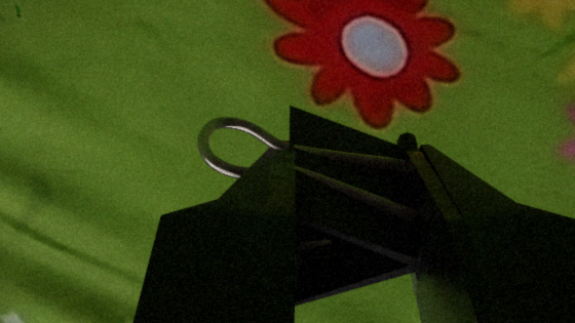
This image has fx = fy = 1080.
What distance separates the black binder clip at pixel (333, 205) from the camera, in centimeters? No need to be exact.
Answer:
12
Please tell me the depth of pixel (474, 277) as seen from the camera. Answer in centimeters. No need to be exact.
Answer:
9
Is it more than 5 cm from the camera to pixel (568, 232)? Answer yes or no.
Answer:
Yes.
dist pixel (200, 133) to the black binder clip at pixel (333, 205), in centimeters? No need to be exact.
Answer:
2
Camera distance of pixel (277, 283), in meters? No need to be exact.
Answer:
0.09
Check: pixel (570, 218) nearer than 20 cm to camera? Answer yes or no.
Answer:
Yes.
